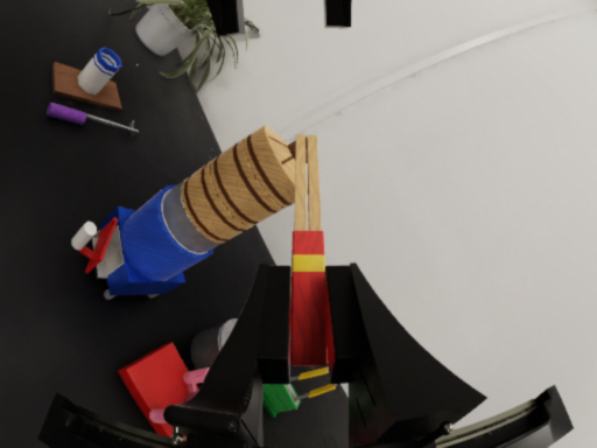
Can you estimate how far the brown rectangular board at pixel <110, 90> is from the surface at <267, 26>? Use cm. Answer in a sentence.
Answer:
Between the surface at <267, 26> and the brown rectangular board at pixel <110, 90>, the distance is 56.1 centimeters.
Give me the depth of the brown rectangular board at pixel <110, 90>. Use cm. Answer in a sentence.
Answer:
The camera sees the brown rectangular board at pixel <110, 90> at a depth of 36.9 centimeters.
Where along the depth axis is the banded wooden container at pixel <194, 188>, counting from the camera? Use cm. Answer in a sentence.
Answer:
The distance between the lens and the banded wooden container at pixel <194, 188> is 21.6 centimeters.
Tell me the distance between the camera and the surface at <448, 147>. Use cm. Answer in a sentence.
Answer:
The distance from the camera to the surface at <448, 147> is 60.1 centimeters.
